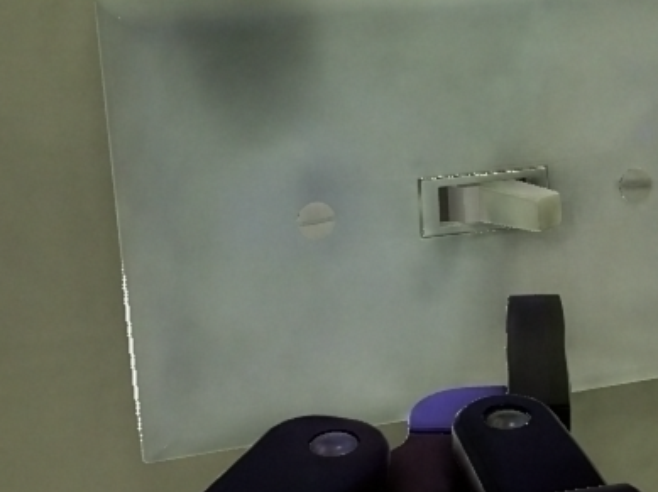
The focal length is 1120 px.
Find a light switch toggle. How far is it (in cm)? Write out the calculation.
Position in the image: (533, 212)
Endpoints: (448, 196), (561, 209)
Size in the image = sqrt((561 - 448)**2 + (209 - 196)**2) = 114 px
Physical size ~ 2.1 cm
Distance = focal length * physical size / size in the image = 1120 * 2.1 / 114 = 20.6 cm
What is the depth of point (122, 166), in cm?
18.4
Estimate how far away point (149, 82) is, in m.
0.18
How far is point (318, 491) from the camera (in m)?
0.11
